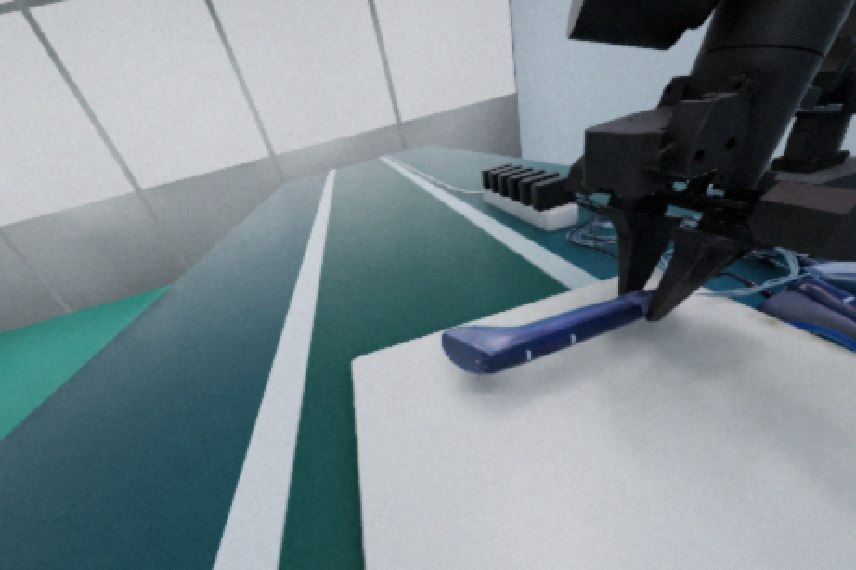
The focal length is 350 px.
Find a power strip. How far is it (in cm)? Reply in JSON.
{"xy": [541, 190], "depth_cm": 54.6}
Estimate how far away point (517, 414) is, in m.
0.24
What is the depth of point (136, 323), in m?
0.62
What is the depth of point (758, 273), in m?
0.35
